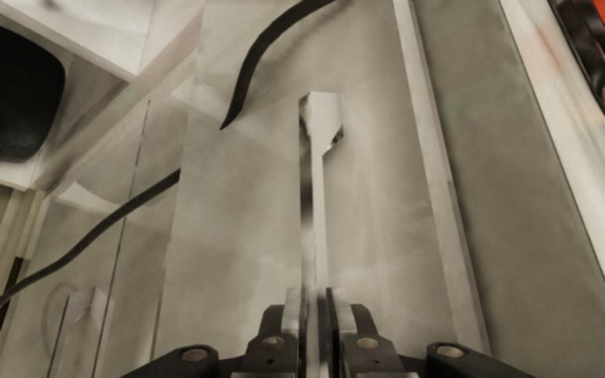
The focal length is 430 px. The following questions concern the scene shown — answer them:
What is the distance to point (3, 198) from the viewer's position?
854 millimetres

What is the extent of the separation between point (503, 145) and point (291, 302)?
10.3 centimetres

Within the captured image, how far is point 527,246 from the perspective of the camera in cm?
14.9

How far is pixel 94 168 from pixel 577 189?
24.71 inches

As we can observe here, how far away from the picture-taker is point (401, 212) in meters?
0.164

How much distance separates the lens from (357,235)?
17.5 centimetres

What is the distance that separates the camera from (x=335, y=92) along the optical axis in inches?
8.60

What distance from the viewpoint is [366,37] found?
0.217m

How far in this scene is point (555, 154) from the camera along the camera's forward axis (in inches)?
6.03

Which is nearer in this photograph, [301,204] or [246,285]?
[301,204]

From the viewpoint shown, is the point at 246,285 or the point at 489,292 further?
the point at 246,285

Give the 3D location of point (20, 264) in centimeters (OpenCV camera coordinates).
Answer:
(-47.9, 12.9, 73.9)

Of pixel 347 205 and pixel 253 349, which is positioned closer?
pixel 253 349

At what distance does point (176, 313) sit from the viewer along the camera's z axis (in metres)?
0.250

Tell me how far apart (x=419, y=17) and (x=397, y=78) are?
58mm

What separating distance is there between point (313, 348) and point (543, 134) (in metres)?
0.112

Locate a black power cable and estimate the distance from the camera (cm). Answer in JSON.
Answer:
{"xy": [313, 7], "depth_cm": 23.3}

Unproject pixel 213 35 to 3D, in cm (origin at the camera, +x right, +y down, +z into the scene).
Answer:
(-7.5, -12.8, 36.3)
